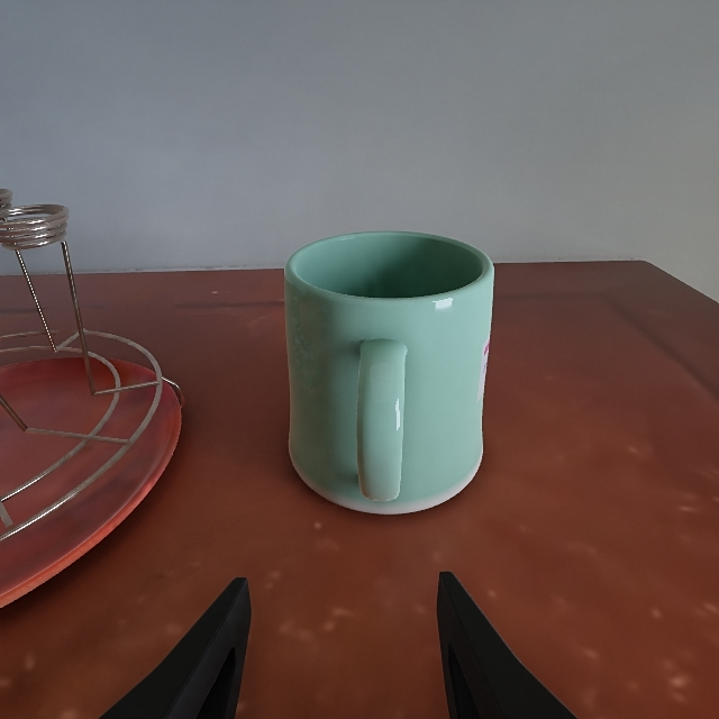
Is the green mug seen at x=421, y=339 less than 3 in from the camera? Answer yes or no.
no
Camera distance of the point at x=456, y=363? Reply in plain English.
Looks like 6.5 in.
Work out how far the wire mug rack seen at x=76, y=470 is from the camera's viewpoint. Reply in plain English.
About 8.6 in.
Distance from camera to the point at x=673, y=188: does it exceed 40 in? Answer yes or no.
no
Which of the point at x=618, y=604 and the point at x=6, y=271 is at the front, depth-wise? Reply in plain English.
The point at x=618, y=604, I think.
